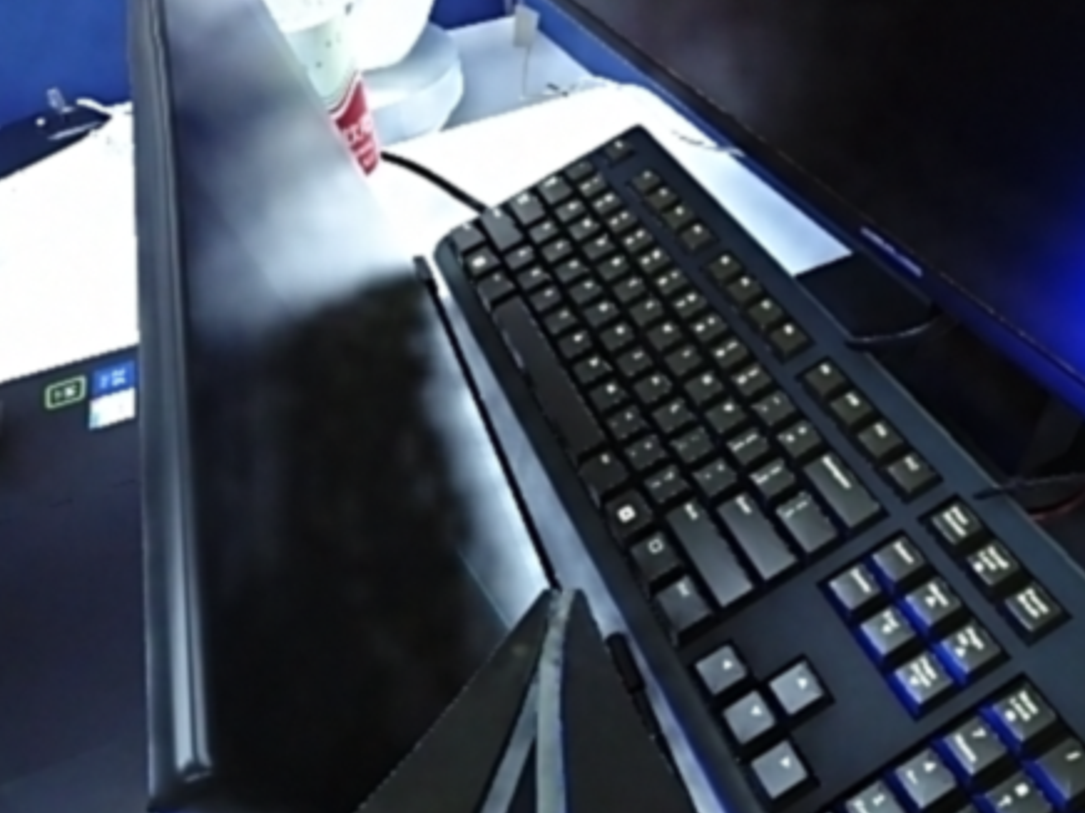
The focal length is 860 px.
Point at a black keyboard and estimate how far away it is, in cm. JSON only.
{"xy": [854, 739], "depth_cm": 28.7}
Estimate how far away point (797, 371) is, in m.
0.380
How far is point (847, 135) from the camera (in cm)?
28.7
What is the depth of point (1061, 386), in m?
0.245
